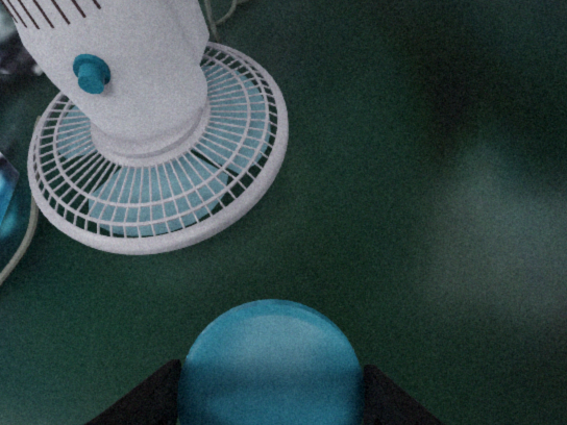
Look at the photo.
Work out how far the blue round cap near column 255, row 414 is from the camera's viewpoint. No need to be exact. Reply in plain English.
About 9 centimeters from the camera.
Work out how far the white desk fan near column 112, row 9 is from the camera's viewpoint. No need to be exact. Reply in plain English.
About 18 centimeters from the camera.
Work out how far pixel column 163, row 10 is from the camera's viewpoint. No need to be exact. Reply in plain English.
About 20 centimeters from the camera.
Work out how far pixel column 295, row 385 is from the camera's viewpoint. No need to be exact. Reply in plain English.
About 9 centimeters from the camera.
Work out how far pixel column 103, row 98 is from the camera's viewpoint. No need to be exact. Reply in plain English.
About 21 centimeters from the camera.
